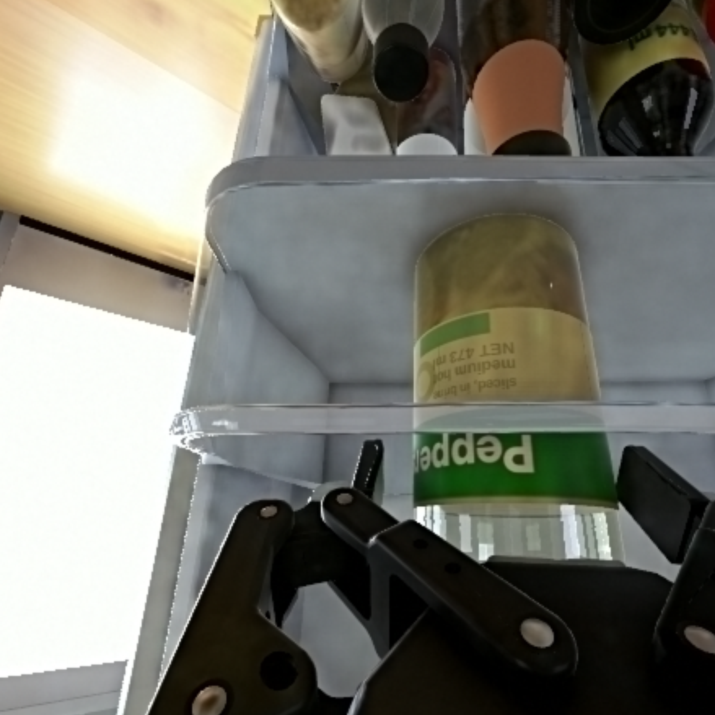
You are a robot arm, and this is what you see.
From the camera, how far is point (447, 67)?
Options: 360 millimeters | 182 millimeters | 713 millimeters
360 millimeters
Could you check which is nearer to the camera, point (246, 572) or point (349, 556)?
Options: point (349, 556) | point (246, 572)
point (246, 572)
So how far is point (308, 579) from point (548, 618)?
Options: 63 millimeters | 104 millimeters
63 millimeters
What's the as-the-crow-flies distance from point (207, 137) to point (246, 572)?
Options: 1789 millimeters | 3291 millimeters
1789 millimeters
